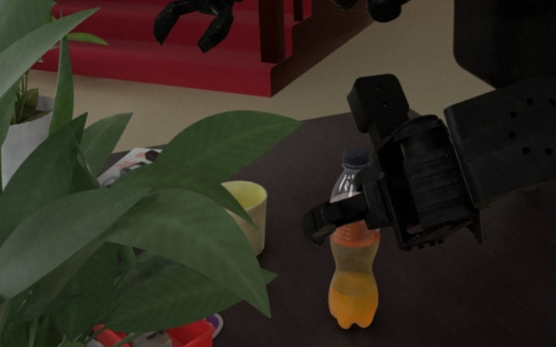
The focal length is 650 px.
(1) Which is the far one, the spot at pixel (62, 188) or the spot at pixel (57, 210)?
Solution: The spot at pixel (62, 188)
(2) Q: distance between the spot at pixel (259, 285) and the potted plant at (63, 205), in m?
Solution: 0.140 metres
(3) So how far is the spot at pixel (62, 188) from the spot at pixel (376, 206), in m?
Solution: 0.299 metres
(4) i need the depth for the spot at pixel (68, 185)
Report lengths in m.
Solution: 0.453 metres
(5) The potted plant at (63, 205) is how far from the camera, in m?
Solution: 0.386 metres
